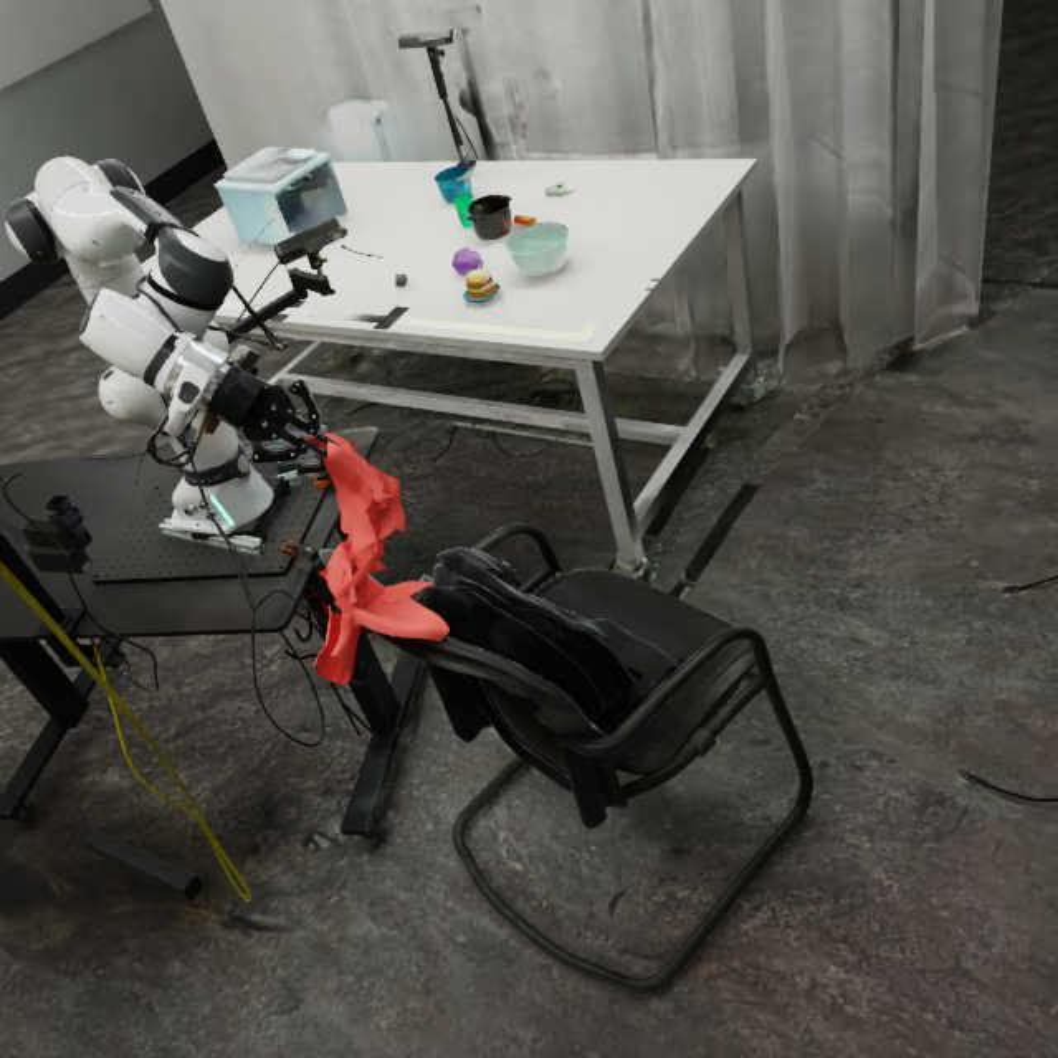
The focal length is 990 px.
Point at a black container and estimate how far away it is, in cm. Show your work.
Location: (495, 223)
Endpoints: (466, 217), (512, 217)
Size in pixels = 512 - 466 = 46 px
Real size ≈ 12.4 cm
Distance = focal length × real size / size in pixels = 990 × 12.4 / 46 = 266.9 cm
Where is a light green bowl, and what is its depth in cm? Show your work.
Location: (534, 260)
Endpoints: (512, 258), (566, 240)
Size in pixels = √((566 - 512)² + (258 - 240)²) = 57 px
Real size ≈ 14.0 cm
Distance = focal length × real size / size in pixels = 990 × 14.0 / 57 = 243.2 cm
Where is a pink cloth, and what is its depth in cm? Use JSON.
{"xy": [361, 495], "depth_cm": 141.9}
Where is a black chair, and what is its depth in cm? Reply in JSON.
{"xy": [693, 726], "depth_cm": 174.1}
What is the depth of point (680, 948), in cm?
192.5
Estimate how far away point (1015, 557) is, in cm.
247.8
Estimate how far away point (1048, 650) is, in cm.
225.6
